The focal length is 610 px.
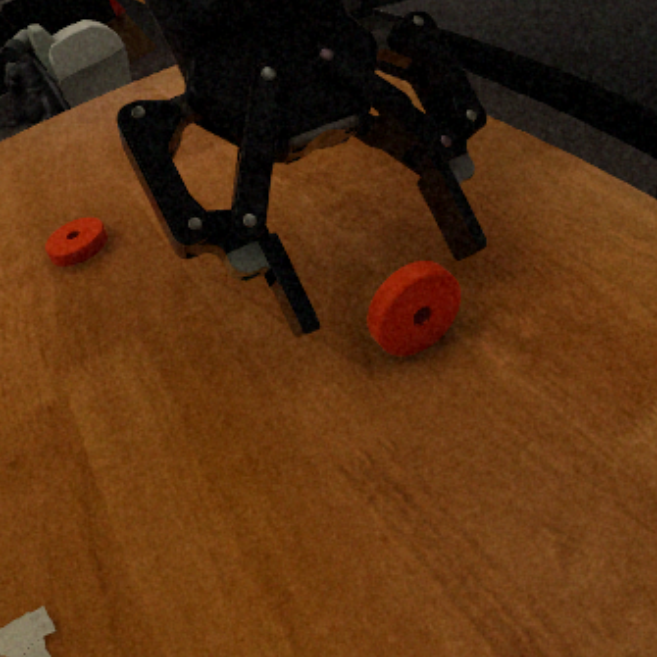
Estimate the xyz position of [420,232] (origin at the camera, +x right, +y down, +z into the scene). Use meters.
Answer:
(0.045, -0.047, 0.293)

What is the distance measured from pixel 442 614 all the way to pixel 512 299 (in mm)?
137

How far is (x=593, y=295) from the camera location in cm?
24.4

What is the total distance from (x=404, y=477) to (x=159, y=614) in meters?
0.091

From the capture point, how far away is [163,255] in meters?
0.311

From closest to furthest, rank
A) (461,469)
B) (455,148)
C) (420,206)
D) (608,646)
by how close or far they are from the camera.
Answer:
1. (608,646)
2. (461,469)
3. (455,148)
4. (420,206)

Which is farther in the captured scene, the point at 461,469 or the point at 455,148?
the point at 455,148

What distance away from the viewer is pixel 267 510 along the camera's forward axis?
0.194 m

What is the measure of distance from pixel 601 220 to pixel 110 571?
26.7 cm

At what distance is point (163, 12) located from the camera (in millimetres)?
211

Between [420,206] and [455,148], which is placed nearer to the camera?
[455,148]

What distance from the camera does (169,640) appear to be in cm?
16.3

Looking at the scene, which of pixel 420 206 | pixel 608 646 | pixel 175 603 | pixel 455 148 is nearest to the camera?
pixel 608 646

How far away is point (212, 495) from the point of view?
201 millimetres

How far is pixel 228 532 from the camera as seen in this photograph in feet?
0.623

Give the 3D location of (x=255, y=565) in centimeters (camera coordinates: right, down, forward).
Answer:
(-2.2, 7.5, 18.0)

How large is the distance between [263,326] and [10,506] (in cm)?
13.0

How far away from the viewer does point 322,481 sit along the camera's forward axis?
200mm

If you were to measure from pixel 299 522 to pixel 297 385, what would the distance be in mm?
60

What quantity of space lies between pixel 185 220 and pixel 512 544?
0.151 m

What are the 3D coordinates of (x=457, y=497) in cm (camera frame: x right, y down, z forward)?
(4.2, 5.4, 18.8)

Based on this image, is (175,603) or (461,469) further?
(461,469)

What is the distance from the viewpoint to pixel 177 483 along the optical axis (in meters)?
0.206
